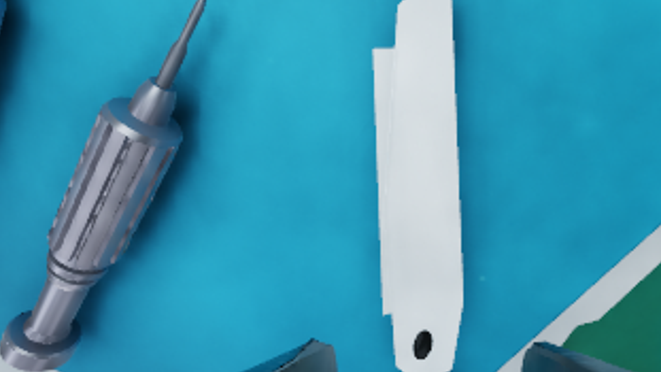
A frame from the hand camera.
Input: From where the camera sits, does the point at (277, 243) lie nearer than the point at (400, 188)?
a) No
b) Yes
Output: a)
Input: What distance separates the point at (11, 18) from the grey screwdriver at (98, 183)?
a) 1.6 centimetres
b) 3.9 centimetres
c) 2.5 centimetres
Output: b)
Input: How much distance separates the camera from the grey screwdriver at (98, 183)?
a) 2.2 centimetres
b) 4.8 centimetres
c) 1.0 centimetres
d) 10.6 centimetres
Output: d)
Input: What's the distance to the point at (35, 81) from the camera position?
a) 48.0 centimetres
b) 5.9 centimetres
c) 23.8 centimetres
d) 11.8 centimetres
Output: d)
Input: the depth at the point at (530, 107)?
a) 5.5 centimetres
b) 9.6 centimetres
Output: b)
Input: Tell me the distance between the camera and the point at (86, 188).
a) 44.3 centimetres
b) 27.8 centimetres
c) 10.9 centimetres
d) 17.4 centimetres
Output: c)
Input: Along the viewing direction, how far away is the point at (353, 37)?
a) 3.0 centimetres
b) 9.9 centimetres
c) 5.4 centimetres
d) 1.7 centimetres
Output: b)
Input: Checking: how far is the point at (11, 18) from my camera right now?
a) 11.3 centimetres
b) 19.4 centimetres
c) 33.4 centimetres
Output: a)
